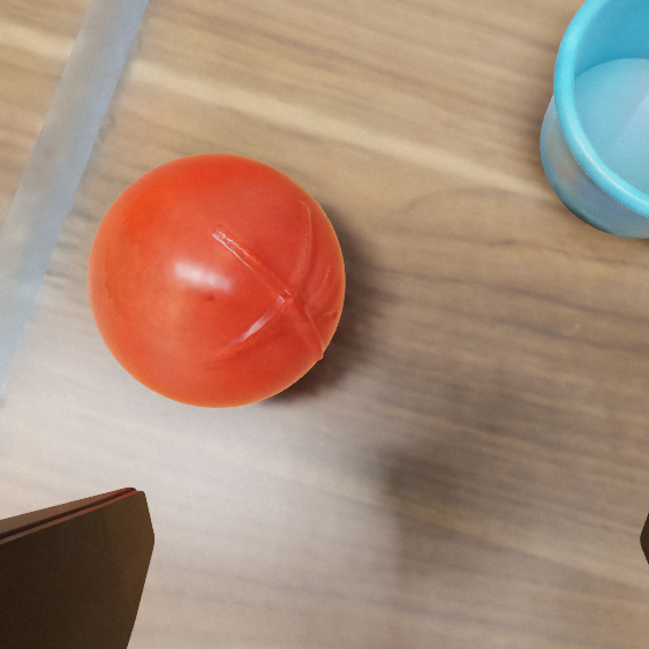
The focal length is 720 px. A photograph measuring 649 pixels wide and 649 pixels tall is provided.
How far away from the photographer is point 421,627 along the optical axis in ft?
0.698

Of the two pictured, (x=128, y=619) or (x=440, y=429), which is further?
(x=440, y=429)

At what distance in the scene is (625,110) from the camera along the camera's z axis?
0.748ft

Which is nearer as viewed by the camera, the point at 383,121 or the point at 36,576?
the point at 36,576

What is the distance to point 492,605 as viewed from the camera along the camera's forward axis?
213 mm

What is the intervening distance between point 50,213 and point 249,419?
0.091 metres

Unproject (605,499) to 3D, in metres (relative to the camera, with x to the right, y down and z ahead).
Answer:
(0.084, 0.053, 0.216)

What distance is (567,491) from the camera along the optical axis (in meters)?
0.216

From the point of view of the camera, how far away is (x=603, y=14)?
19.7cm

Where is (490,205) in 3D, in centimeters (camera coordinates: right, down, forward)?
(5.3, -3.8, 22.8)

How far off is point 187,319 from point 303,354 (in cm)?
3.1

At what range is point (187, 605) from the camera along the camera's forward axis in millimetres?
215

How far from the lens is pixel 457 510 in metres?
0.217

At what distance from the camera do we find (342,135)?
23.2 cm

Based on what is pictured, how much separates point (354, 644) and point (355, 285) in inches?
4.22

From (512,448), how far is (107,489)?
12.3cm

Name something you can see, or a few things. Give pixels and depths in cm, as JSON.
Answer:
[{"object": "light blue cup", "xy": [641, 131], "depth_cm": 22.7}, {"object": "red toy ball", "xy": [261, 259], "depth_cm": 16.1}]
